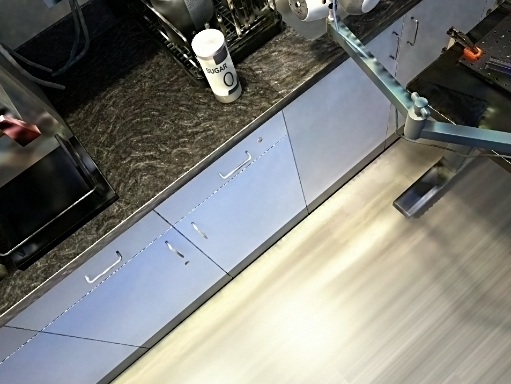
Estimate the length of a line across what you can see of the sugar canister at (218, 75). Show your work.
Actual size ≈ 7.3 cm
Endpoints: (208, 80), (235, 69)
Apparent size = √((235 − 208)² + (80 − 69)²) = 29 px
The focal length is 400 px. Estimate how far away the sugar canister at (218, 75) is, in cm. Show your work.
Depth = focal length × actual size ÷ apparent size = 400 × 7.3 ÷ 29 = 100.7 cm
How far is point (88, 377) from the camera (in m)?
1.459
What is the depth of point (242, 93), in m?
1.077
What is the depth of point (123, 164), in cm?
104.0
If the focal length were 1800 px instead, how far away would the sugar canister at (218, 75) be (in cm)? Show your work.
Depth = focal length × actual size ÷ apparent size = 1800 × 7.3 ÷ 29 = 453.1 cm
